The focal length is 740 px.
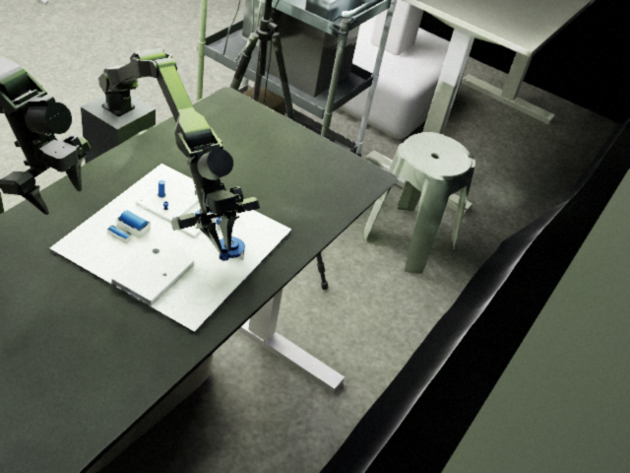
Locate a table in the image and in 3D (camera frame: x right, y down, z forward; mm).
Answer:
(500, 17), at (701, -828, 2779)

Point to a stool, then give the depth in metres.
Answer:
(436, 176), 2.668 metres

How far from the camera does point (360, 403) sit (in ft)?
8.029

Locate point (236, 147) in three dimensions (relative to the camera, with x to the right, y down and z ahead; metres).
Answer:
(-0.208, -0.236, 1.952)

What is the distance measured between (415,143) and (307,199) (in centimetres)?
106.3

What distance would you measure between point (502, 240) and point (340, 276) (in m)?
0.780

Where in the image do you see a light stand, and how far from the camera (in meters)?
(269, 31), 2.238 meters

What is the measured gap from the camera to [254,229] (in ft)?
5.659

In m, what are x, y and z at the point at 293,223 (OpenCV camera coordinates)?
(-0.051, -0.032, 1.770)

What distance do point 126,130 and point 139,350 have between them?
2.460ft

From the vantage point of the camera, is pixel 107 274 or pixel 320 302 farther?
pixel 320 302

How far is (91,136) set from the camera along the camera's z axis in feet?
6.642

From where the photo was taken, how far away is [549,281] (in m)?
3.017

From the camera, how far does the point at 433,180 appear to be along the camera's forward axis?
8.746ft

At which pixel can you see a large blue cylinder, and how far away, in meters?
(127, 218), 1.645 meters

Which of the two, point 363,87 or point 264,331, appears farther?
point 363,87

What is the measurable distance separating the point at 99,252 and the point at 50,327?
0.710 feet

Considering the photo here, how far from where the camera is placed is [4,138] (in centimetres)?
315.4

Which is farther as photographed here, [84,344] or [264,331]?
[264,331]

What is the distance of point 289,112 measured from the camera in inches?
93.77

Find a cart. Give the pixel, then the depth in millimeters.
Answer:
[339, 30], 2559 millimeters

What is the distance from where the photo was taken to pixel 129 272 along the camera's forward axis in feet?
5.091
